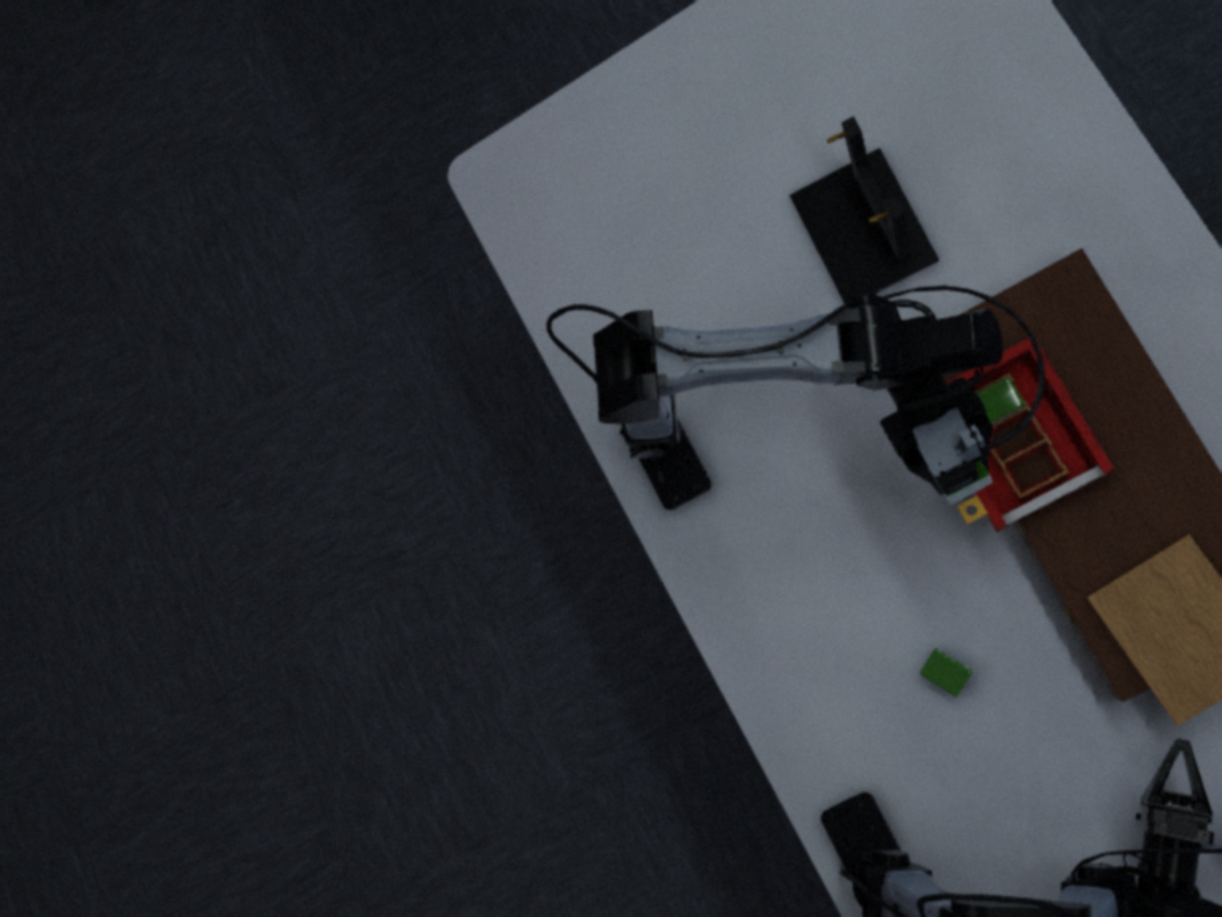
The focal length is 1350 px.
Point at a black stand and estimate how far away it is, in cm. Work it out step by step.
Pixel: (842, 207)
Edge pixels: (808, 233), (900, 186)
Size in pixels = sqrt((900 - 808)^2 + (233 - 186)^2) = 103 px
True size: about 13.0 cm
Distance = focal length * true size / size in pixels = 1350 * 13.0 / 103 = 170.4 cm
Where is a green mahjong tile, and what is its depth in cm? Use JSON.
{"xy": [944, 671], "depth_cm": 163.4}
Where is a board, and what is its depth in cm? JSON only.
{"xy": [1175, 658], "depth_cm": 150.6}
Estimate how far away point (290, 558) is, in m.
2.723
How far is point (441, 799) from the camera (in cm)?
257.8
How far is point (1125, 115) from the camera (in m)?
1.688
